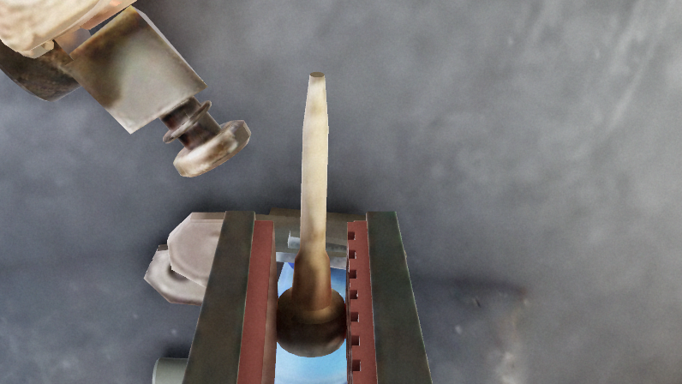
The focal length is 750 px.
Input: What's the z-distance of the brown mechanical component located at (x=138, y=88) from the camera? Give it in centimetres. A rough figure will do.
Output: About 15 cm.
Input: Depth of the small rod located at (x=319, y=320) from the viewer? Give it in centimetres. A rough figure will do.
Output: Depth: 12 cm.
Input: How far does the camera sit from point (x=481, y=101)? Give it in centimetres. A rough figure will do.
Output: 20 cm, roughly.
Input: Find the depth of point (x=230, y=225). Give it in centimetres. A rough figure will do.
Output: 11 cm from the camera.
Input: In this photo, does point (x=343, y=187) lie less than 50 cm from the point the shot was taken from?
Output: yes
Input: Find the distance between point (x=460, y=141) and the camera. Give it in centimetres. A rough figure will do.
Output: Around 20 cm.
